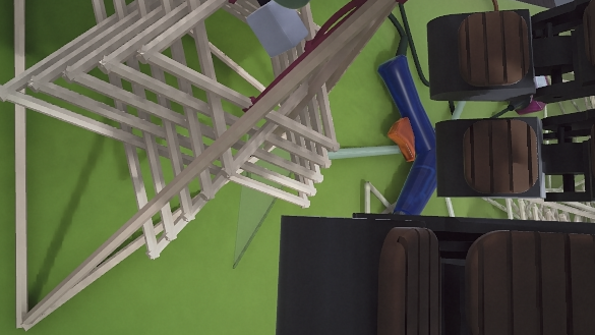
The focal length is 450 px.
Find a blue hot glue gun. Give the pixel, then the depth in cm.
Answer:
(400, 85), 36.8 cm

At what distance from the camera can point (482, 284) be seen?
2.49 inches

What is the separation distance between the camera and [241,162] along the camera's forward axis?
0.14 metres

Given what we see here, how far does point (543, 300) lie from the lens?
0.06m

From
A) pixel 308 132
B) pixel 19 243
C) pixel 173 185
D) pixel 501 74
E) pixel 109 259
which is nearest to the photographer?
pixel 501 74

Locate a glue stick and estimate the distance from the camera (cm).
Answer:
(353, 153), 33.0 cm

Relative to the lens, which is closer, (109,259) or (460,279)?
(460,279)

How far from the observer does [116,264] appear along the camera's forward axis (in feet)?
0.68

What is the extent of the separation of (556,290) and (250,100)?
0.324ft

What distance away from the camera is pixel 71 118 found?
5.55 inches

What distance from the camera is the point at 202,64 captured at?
13.5cm

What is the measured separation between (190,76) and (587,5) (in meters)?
0.10

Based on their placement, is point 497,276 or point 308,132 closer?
point 497,276

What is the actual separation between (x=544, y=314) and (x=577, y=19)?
8.4cm

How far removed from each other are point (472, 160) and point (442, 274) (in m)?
0.05

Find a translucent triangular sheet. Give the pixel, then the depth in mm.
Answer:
(249, 226), 264 mm

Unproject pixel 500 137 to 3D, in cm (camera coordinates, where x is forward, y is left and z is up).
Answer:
(10.8, -4.8, 0.7)

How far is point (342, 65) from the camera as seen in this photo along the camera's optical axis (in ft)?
0.53

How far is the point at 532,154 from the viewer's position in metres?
0.11

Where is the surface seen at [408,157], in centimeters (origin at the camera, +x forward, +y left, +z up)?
(36.8, -9.0, 0.8)
